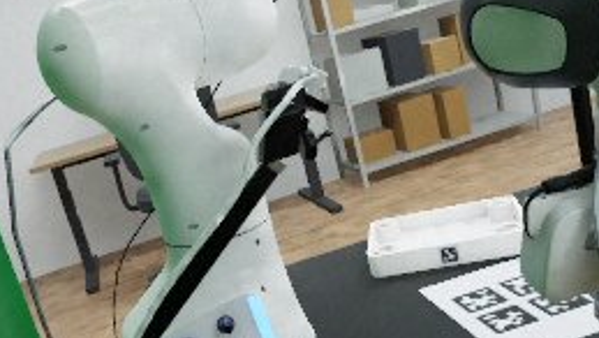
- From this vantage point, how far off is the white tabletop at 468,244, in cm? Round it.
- 91 centimeters
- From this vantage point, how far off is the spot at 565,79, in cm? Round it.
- 46 centimeters
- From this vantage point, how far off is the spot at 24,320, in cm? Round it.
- 181 centimeters
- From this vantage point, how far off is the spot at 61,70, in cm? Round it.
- 55 centimeters
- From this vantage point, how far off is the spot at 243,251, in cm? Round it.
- 65 centimeters
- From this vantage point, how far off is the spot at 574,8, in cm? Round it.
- 43 centimeters
